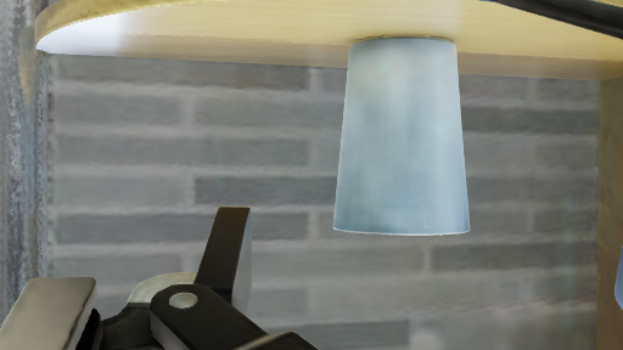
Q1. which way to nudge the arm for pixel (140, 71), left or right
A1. left

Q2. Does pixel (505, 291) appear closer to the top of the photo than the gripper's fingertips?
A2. no

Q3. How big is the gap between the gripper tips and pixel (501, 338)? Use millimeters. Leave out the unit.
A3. 192

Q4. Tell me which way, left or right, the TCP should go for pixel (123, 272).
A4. left

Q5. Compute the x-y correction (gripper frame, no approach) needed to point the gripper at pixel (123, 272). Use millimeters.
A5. left 109, down 73

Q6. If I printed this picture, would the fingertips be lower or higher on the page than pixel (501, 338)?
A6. higher

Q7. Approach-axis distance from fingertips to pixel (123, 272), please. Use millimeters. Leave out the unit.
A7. 94

